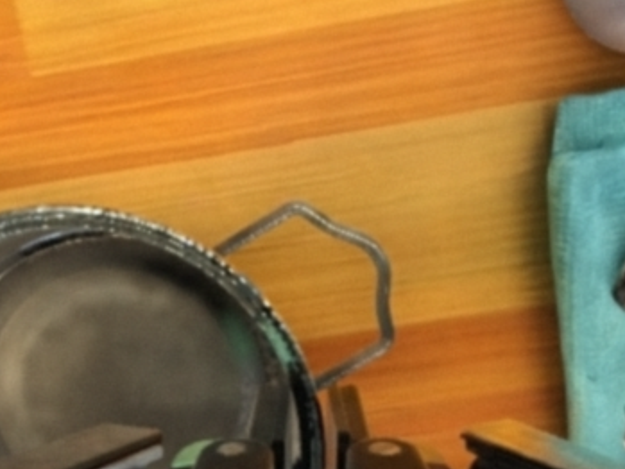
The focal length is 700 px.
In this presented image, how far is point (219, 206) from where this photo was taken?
207 mm

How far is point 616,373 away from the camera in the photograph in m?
0.198

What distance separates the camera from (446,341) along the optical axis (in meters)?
0.215

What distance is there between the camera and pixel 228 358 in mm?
167

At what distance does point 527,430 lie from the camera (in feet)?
0.358

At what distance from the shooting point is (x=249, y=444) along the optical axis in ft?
0.369

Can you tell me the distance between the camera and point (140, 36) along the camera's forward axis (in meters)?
0.197

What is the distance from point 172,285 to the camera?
0.164 m

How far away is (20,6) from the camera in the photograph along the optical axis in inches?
7.69
